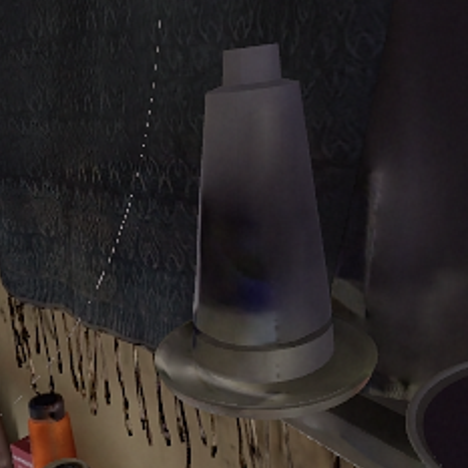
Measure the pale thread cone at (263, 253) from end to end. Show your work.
Real span: about 13.1 cm
Edge pixels: (263, 46), (263, 383)
Span in the image = 383 - 46 = 337 px
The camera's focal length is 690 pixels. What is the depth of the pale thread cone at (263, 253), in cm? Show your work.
Distance from the camera = focal length * real span / span in the image = 690 * 13.1 / 337 = 26.8 cm
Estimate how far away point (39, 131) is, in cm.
49.0
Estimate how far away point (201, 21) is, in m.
0.349
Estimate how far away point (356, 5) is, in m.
0.287
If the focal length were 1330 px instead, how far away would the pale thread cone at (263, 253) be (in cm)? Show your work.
Distance from the camera = focal length * real span / span in the image = 1330 * 13.1 / 337 = 51.7 cm
